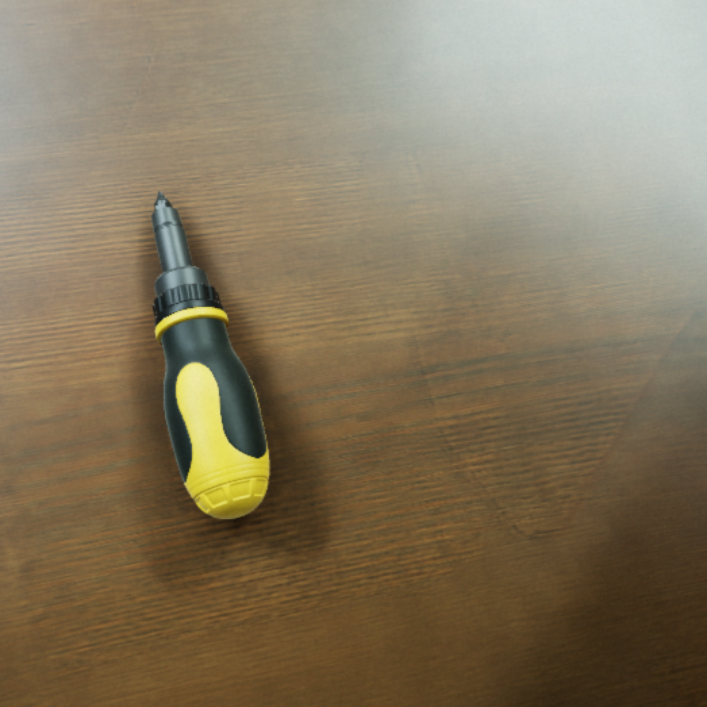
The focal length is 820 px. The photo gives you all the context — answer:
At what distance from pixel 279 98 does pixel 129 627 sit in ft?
0.667

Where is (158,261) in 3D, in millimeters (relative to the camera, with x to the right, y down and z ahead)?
(-71, -34, 296)

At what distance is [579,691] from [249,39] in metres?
0.272

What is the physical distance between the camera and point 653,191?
333mm

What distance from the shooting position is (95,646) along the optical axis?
0.845ft

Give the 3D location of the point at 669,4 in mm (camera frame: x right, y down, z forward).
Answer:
(142, -157, 363)

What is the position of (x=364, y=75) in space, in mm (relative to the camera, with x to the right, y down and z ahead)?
(4, -114, 331)

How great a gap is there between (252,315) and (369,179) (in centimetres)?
7.3

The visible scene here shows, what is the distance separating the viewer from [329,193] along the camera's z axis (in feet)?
1.029

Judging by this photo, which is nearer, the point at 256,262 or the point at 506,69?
the point at 256,262

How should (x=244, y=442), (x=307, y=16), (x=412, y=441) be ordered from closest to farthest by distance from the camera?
(x=244, y=442) → (x=412, y=441) → (x=307, y=16)

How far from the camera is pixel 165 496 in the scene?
273 mm

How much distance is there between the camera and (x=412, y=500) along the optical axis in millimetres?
284

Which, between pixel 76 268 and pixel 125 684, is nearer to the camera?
pixel 125 684

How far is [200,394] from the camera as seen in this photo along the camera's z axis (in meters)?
0.254

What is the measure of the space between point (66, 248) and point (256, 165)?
77mm

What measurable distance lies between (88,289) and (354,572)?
136mm

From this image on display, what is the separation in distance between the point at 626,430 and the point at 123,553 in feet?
0.597

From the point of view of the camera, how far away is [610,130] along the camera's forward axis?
33.9 centimetres

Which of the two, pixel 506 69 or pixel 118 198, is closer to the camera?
pixel 118 198

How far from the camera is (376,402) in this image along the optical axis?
0.292 m

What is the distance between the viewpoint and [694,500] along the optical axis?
29.8 centimetres

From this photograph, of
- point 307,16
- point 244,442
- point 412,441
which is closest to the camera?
point 244,442
